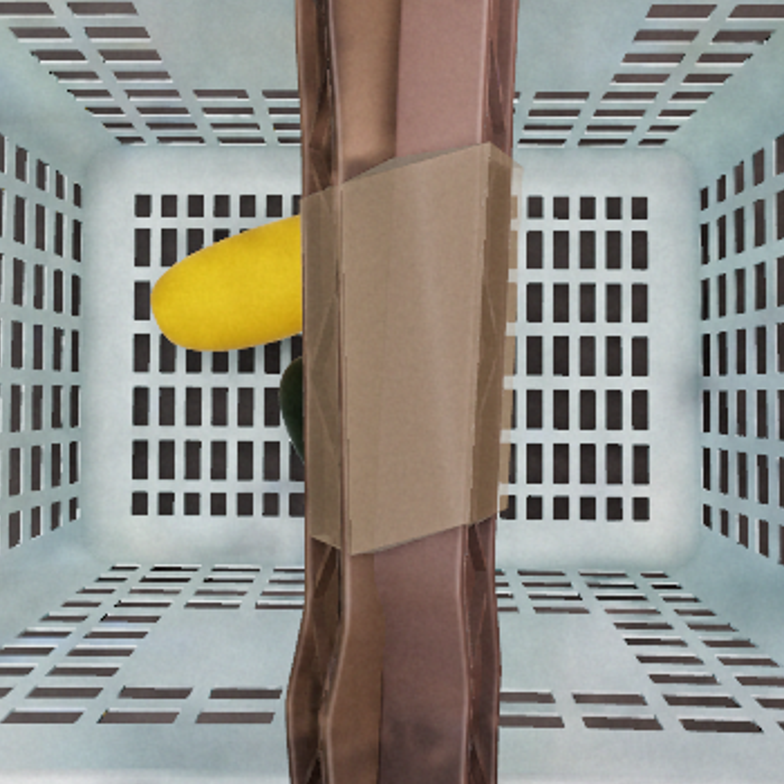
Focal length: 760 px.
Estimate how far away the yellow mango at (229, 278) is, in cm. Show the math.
Actual size ≈ 5.2 cm
Edges: (219, 241), (249, 346)
Apparent size = √((249 - 219)² + (346 - 241)²) = 109 px
Depth = focal length × actual size / apparent size = 760 × 5.2 / 109 = 36.3 cm
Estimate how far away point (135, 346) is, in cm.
41.0
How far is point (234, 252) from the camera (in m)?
0.356
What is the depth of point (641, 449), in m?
0.408
